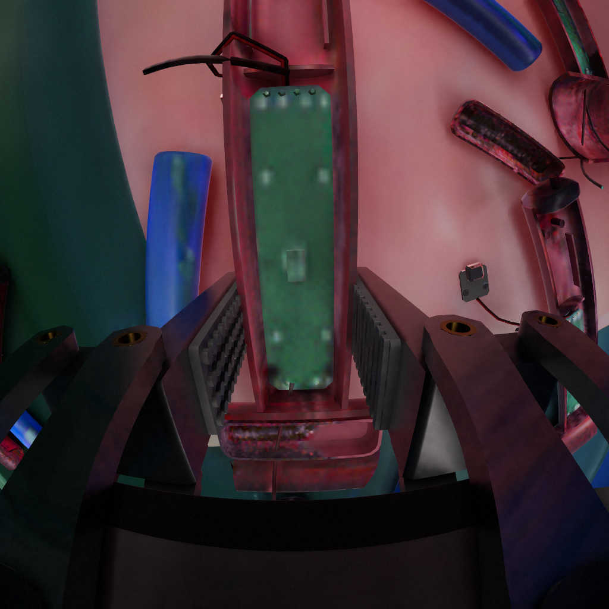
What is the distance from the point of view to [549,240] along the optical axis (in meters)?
0.13

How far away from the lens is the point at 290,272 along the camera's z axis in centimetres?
9.3

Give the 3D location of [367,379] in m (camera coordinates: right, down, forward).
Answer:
(0.015, 0.017, 0.069)

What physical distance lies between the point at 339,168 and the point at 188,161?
0.190 ft

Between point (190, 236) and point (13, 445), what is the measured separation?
299 millimetres

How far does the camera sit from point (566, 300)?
140mm

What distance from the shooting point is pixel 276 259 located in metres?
0.09

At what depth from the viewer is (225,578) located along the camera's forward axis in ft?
0.05

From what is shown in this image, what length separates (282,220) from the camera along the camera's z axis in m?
0.09

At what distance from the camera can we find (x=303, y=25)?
0.232 feet

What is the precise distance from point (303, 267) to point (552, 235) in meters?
0.14

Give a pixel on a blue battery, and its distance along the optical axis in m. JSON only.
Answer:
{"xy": [520, 49], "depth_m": 0.082}

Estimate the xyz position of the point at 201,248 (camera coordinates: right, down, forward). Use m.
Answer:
(-0.044, -0.024, 0.124)

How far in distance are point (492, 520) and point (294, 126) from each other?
0.303 ft

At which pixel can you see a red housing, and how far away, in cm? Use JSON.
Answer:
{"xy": [567, 104], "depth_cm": 10.3}

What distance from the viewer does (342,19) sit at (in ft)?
0.20

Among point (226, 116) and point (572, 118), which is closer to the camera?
point (226, 116)

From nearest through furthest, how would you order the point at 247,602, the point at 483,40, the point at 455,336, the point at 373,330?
the point at 247,602
the point at 455,336
the point at 373,330
the point at 483,40

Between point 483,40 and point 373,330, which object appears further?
point 483,40
